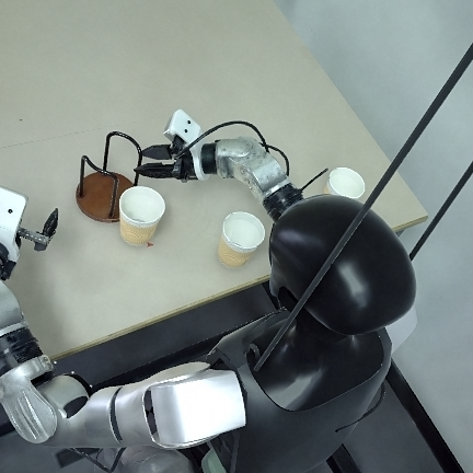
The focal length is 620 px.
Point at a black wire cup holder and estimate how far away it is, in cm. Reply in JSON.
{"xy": [97, 192], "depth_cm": 107.6}
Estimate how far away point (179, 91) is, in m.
1.28
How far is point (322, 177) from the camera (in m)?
1.27
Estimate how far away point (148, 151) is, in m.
1.02
